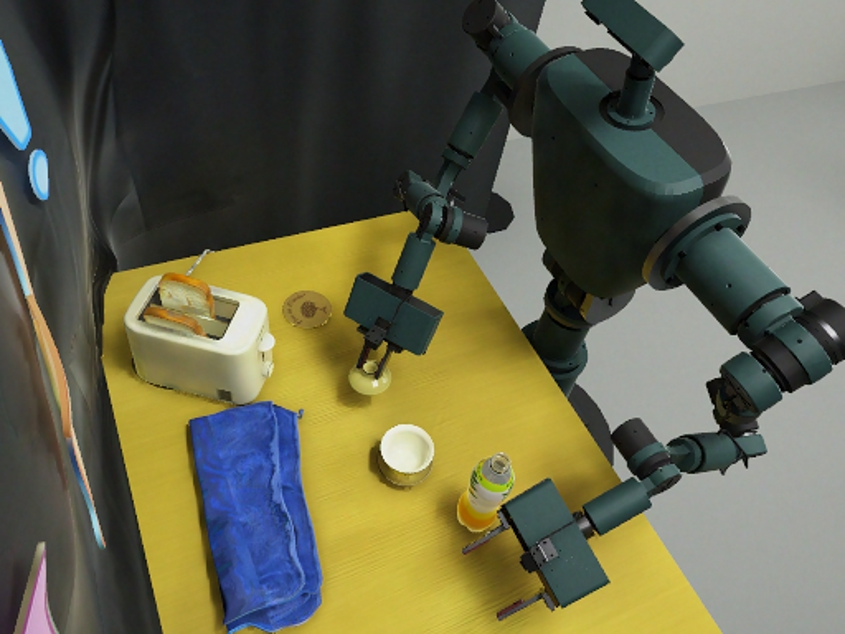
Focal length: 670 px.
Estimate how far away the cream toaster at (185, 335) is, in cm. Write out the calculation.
True size ≈ 25.2 cm
Edges: (123, 320), (272, 357)
Size in pixels = √((272 − 123)² + (357 − 320)²) = 154 px
Distance = focal length × true size / size in pixels = 670 × 25.2 / 154 = 109.6 cm
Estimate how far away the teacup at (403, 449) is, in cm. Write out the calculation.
True size ≈ 8.8 cm
Edges: (381, 449), (434, 449)
Size in pixels = 434 − 381 = 53 px
Distance = focal length × true size / size in pixels = 670 × 8.8 / 53 = 111.2 cm
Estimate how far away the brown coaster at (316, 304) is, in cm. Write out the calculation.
True size ≈ 9.7 cm
Edges: (282, 309), (331, 309)
Size in pixels = 331 − 282 = 49 px
Distance = focal length × true size / size in pixels = 670 × 9.7 / 49 = 132.6 cm
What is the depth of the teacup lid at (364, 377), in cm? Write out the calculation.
True size ≈ 7.4 cm
Edges: (348, 377), (391, 377)
Size in pixels = 391 − 348 = 43 px
Distance = focal length × true size / size in pixels = 670 × 7.4 / 43 = 115.3 cm
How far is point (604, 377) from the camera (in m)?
2.295
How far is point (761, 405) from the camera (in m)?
0.828
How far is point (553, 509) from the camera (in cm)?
91.3
